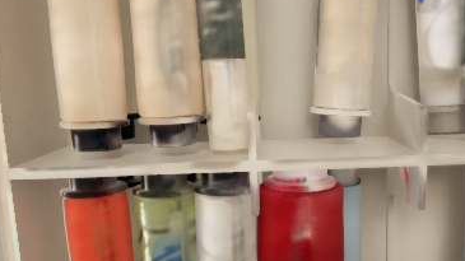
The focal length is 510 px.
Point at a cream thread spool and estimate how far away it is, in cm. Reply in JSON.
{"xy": [156, 14], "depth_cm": 10.8}
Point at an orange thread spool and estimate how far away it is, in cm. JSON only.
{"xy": [103, 234], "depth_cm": 11.8}
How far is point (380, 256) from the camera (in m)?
0.150
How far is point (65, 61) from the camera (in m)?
0.109
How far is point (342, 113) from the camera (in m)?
0.123
